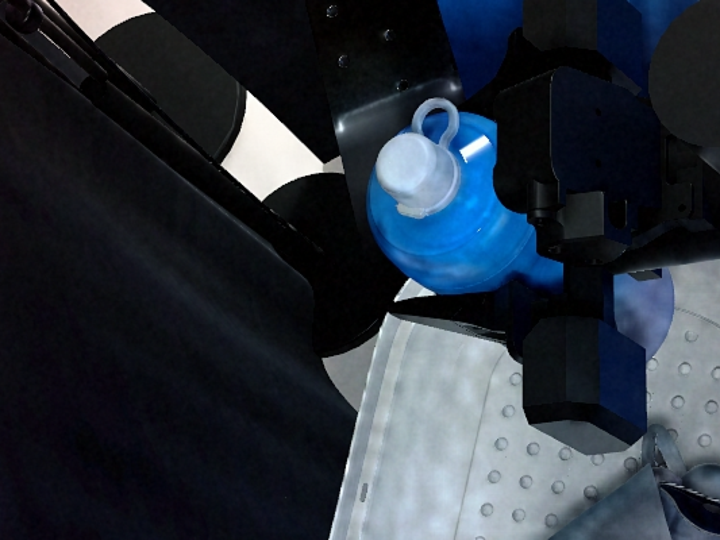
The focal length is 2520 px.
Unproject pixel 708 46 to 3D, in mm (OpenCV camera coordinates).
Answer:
(119, -76, 859)

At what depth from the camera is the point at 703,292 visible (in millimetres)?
1178

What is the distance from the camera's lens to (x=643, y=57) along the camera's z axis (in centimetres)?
123.0

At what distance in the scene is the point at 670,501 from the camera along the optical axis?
1.106m

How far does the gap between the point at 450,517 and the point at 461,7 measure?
26.4cm

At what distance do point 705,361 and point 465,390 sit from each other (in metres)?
0.118

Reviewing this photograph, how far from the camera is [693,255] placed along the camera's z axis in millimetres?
951

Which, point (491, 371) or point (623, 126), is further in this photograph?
point (491, 371)

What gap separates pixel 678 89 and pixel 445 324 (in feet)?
0.588

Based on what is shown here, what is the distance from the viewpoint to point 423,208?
95.8cm

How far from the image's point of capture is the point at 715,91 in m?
0.853

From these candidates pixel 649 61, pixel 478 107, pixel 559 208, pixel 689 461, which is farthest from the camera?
pixel 649 61

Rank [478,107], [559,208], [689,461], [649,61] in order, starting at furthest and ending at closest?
1. [649,61]
2. [689,461]
3. [478,107]
4. [559,208]

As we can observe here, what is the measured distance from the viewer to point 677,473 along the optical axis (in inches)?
44.54

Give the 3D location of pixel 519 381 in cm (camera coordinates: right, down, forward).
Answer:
(7.6, 5.3, 119.9)

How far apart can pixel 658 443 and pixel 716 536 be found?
2.03 inches

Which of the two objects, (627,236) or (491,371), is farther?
(491,371)

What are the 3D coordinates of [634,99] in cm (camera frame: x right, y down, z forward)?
(10.2, -6.3, 93.4)

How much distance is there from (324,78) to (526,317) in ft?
1.186

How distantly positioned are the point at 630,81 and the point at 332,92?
1.014ft

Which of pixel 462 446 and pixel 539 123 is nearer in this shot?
pixel 539 123

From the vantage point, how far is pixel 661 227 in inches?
36.67

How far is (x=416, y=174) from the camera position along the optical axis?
0.944 m
